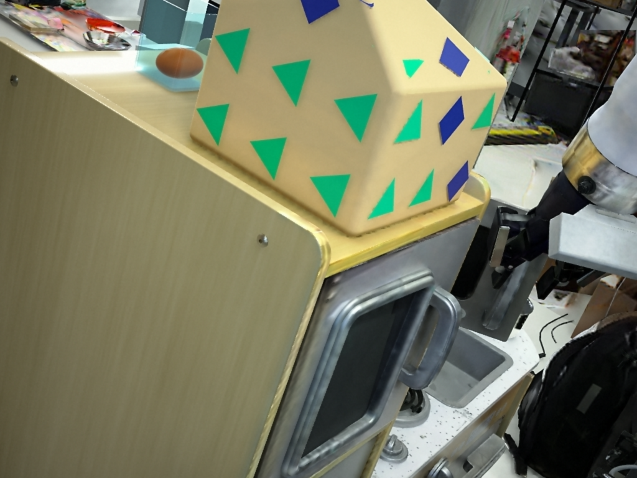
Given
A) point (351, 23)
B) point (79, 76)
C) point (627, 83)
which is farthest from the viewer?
point (79, 76)

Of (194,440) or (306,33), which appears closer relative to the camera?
(306,33)

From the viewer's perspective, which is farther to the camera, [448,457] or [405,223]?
[448,457]

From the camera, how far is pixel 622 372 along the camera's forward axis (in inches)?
83.33

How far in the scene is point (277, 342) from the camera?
58.1 centimetres

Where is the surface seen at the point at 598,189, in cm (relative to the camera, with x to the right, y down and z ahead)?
(24.7, -4.4, 72.6)

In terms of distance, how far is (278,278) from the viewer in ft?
1.868

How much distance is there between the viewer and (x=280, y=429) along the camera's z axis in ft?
2.087

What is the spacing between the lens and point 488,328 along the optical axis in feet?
3.138

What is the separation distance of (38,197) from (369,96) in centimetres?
31.6

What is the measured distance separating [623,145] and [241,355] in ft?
1.199

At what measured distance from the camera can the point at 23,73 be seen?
685 mm

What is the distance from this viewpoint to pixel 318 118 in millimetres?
596

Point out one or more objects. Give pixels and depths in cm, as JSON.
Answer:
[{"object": "colored toy block", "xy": [271, 79], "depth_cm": 61.5}]

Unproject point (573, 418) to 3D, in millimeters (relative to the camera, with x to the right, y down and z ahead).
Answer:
(660, 465, 2127)

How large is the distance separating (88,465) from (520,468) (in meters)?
1.617

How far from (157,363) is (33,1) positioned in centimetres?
195.8

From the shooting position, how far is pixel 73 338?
0.716m
